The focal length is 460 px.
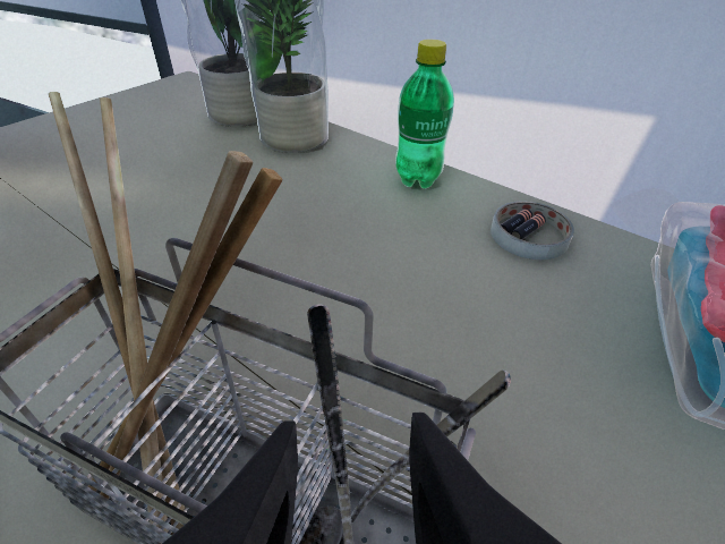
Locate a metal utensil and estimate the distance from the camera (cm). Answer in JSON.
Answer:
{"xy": [497, 388], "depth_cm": 16.9}

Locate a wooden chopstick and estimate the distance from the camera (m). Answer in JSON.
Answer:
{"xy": [105, 275], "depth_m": 0.236}

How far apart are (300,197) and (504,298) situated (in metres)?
0.273

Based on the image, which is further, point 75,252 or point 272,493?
point 75,252

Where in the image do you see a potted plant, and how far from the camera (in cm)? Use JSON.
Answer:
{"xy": [276, 57], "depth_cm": 56.3}

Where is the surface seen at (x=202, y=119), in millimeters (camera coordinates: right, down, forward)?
(-254, -242, 731)

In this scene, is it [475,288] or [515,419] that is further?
[475,288]

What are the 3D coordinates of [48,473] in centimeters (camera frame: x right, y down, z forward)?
(-15.4, 9.8, 22.5)

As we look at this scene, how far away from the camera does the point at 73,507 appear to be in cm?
29.4

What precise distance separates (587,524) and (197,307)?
274 millimetres

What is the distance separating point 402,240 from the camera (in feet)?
1.661

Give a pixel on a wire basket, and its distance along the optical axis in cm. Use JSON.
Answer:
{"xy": [205, 449], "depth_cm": 30.1}

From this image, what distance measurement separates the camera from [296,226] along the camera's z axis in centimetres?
52.3

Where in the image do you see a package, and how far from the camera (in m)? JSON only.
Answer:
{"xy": [691, 258], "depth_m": 0.346}

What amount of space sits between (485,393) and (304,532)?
14.8 centimetres

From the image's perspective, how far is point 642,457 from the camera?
1.067 ft

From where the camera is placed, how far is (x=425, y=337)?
40.4cm

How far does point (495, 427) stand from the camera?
1.117ft

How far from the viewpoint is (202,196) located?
1.855ft

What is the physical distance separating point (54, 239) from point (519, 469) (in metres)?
0.505

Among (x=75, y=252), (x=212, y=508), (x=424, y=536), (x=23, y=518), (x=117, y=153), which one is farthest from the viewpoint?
(x=75, y=252)

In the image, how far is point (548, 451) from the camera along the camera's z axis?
32.7 centimetres
